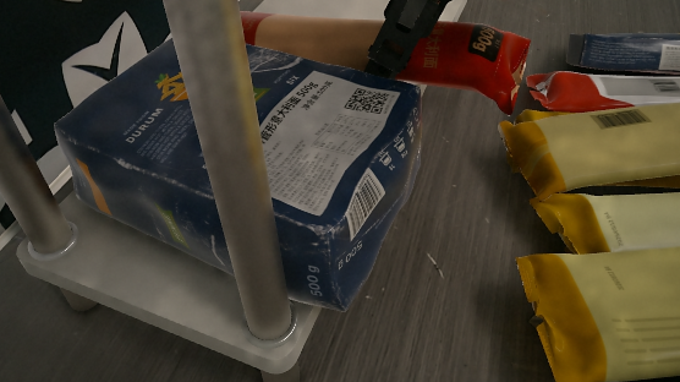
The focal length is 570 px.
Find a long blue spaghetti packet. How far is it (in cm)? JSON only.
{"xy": [657, 58], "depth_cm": 51.0}
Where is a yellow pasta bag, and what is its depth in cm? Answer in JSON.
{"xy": [661, 152], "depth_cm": 41.0}
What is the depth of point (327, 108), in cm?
35.2
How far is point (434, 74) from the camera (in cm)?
39.6
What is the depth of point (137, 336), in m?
0.38
